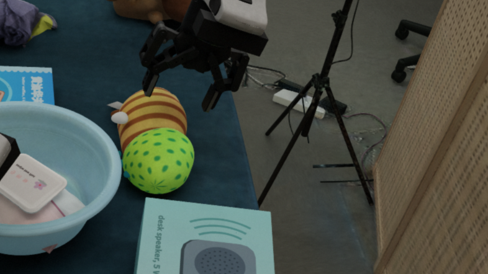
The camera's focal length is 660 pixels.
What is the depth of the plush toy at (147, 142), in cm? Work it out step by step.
Actual size ≈ 10.0 cm
Opposite edges: (121, 149), (186, 133)
Apparent size = sqrt((186 - 121)^2 + (149 - 133)^2) = 67 px
Depth = focal length * actual size / apparent size = 660 * 10.0 / 67 = 98.5 cm
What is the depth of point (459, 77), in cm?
160.8
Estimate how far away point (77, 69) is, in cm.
117.1
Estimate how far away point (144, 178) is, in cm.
93.3
